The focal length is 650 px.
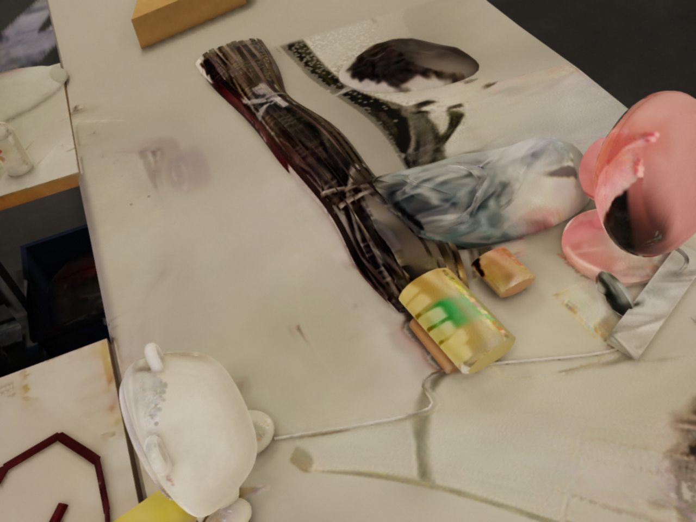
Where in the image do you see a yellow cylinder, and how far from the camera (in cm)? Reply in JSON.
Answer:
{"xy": [462, 323], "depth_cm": 107.7}

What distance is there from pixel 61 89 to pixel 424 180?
109.5 cm

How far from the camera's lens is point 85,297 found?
2.110 metres

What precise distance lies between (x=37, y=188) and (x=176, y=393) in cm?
94.1

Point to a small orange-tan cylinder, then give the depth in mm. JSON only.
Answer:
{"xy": [502, 269], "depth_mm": 1180}

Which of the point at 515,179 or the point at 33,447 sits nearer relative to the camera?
the point at 33,447

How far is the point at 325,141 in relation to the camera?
4.758ft

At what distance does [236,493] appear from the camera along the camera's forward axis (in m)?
0.924

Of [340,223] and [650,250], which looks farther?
[340,223]

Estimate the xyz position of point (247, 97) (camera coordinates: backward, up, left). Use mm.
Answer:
(-1610, 403, 247)

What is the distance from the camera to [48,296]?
216.7 cm

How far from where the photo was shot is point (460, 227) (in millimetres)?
1270

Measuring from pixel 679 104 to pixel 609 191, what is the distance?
0.177 meters

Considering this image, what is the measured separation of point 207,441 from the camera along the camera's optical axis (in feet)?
2.604

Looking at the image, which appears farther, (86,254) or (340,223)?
(86,254)

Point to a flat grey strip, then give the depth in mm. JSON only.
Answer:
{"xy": [631, 334], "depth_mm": 1076}

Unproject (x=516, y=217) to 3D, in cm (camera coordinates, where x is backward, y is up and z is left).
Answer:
(-126.5, 8.5, -32.7)

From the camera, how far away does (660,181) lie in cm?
102.7

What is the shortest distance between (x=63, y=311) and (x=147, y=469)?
4.840 feet

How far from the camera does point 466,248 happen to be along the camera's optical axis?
1272 mm
